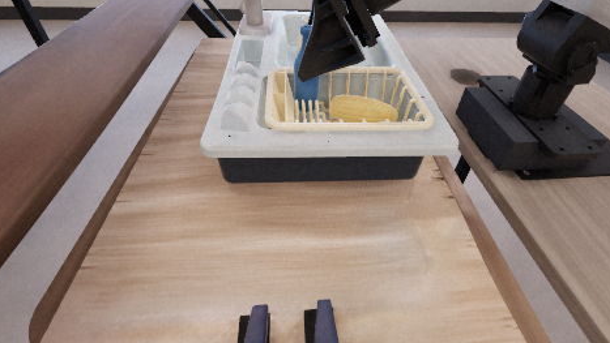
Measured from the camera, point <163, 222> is 0.343 m away.
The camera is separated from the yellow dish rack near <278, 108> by 0.368 m.
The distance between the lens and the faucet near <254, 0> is 0.457 m.
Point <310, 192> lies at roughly 0.370 m from the camera.
